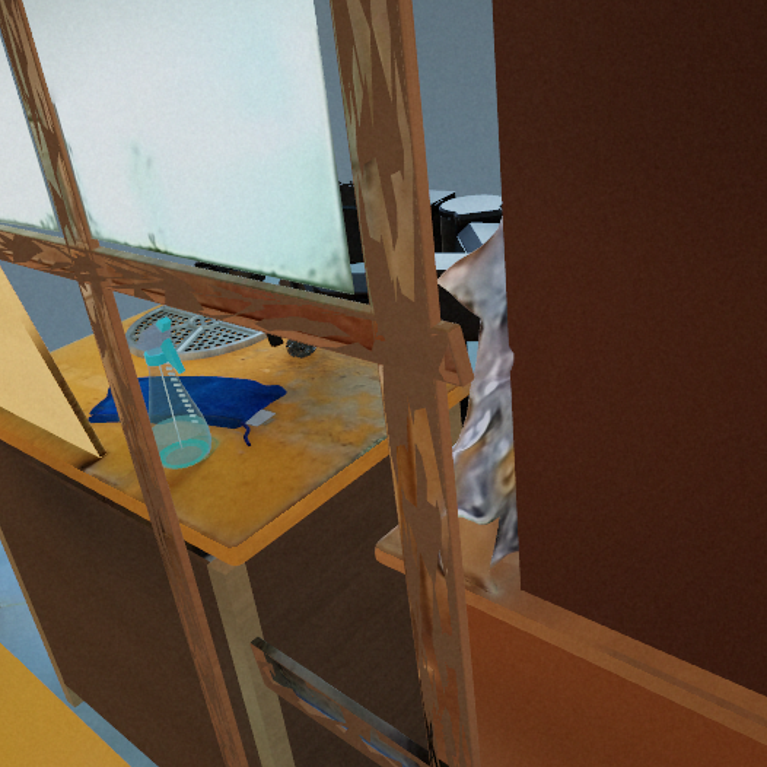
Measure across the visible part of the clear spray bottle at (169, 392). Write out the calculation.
Real span: about 18.6 cm
Endpoints: (151, 325), (190, 464)
Apparent span = sqrt((190 - 151)^2 + (464 - 325)^2) = 144 px
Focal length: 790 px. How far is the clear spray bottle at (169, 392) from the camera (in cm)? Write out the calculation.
Distance from the camera = focal length * real span / apparent span = 790 * 18.6 / 144 = 102.0 cm
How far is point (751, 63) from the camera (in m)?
0.37
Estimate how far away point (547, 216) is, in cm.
47.6
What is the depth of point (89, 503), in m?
1.04
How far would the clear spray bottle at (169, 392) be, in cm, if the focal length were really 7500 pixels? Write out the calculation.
Distance from the camera = focal length * real span / apparent span = 7500 * 18.6 / 144 = 968.8 cm
